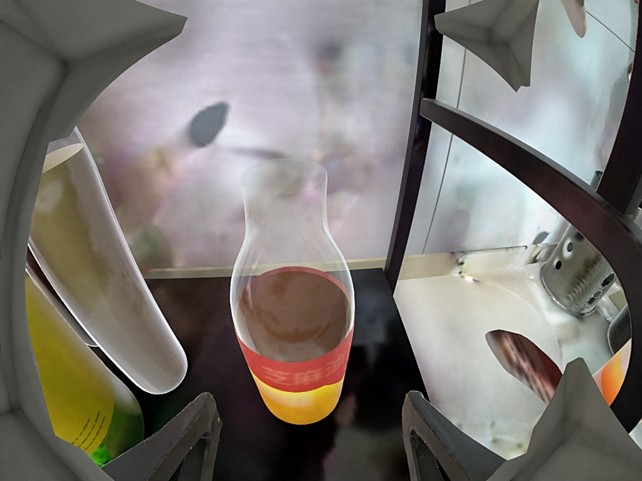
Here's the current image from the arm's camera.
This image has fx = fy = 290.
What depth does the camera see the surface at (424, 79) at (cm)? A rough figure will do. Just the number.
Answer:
16
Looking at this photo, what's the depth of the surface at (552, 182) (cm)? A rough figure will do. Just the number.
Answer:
7
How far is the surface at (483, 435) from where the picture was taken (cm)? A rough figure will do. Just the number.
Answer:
17
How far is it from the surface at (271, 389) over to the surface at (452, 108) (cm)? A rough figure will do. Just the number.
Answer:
18
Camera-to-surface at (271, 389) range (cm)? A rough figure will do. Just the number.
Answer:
12
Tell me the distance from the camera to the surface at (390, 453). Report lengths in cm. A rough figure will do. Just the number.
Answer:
14
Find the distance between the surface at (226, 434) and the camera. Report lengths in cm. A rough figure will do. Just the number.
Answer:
15
